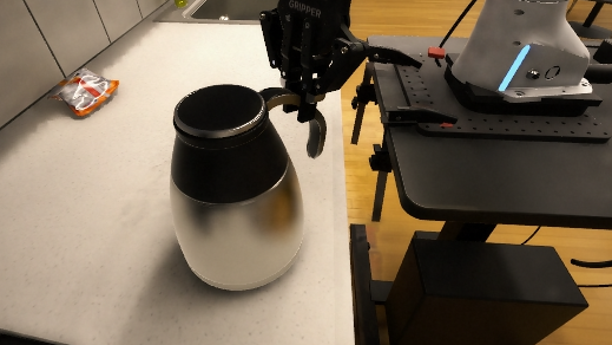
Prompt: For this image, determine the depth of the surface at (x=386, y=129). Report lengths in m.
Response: 0.540

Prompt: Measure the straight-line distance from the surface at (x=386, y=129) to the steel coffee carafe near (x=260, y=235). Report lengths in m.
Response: 0.327

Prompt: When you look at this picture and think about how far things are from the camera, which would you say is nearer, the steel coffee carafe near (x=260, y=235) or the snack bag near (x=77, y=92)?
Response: steel coffee carafe

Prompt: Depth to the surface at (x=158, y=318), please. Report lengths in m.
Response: 0.335

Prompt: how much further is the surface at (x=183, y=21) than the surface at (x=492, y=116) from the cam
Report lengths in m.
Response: 0.446

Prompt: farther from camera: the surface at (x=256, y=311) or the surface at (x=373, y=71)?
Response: surface at (x=373, y=71)

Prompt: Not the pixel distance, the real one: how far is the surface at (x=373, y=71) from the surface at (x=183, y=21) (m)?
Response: 0.664

